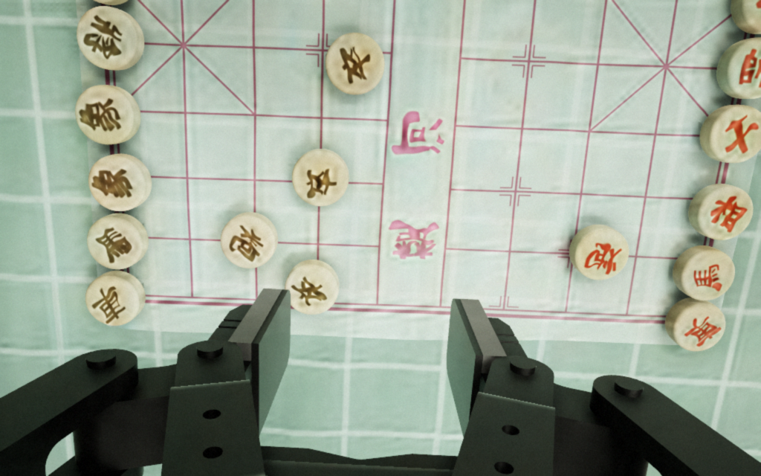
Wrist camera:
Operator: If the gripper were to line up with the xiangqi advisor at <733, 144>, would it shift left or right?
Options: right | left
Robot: right
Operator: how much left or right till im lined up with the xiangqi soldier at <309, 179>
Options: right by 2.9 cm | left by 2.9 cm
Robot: left by 2.9 cm
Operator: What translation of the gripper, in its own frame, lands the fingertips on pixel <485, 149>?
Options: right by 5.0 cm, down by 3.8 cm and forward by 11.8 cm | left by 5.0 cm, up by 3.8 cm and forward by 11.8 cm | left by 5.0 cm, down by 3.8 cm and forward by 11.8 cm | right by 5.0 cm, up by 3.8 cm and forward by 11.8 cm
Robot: right by 5.0 cm, up by 3.8 cm and forward by 11.8 cm
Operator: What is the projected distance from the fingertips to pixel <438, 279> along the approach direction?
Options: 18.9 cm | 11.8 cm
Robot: 11.8 cm
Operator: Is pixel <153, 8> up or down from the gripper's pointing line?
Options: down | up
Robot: up
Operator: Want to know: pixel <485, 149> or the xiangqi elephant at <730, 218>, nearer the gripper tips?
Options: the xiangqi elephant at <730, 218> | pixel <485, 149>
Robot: pixel <485, 149>
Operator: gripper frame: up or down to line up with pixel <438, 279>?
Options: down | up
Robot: down
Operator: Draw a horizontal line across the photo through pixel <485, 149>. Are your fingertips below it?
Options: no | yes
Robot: yes
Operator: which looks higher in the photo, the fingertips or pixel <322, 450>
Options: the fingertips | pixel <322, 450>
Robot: the fingertips
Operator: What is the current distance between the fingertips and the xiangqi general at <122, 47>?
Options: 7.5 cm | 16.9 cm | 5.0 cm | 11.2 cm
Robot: 16.9 cm
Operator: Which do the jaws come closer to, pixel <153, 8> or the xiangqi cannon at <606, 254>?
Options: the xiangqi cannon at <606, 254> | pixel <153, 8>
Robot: the xiangqi cannon at <606, 254>
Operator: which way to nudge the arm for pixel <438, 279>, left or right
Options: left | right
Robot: right
